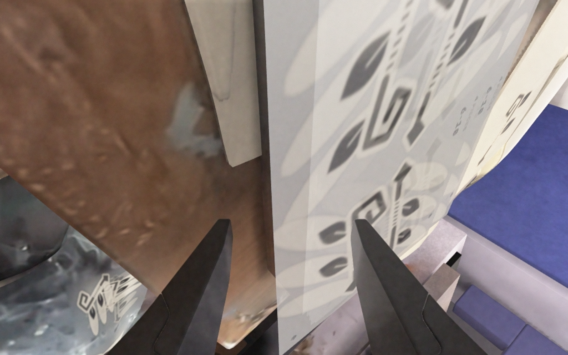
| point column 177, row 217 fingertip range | 0.057 meters |
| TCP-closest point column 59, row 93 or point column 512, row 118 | point column 59, row 93 |
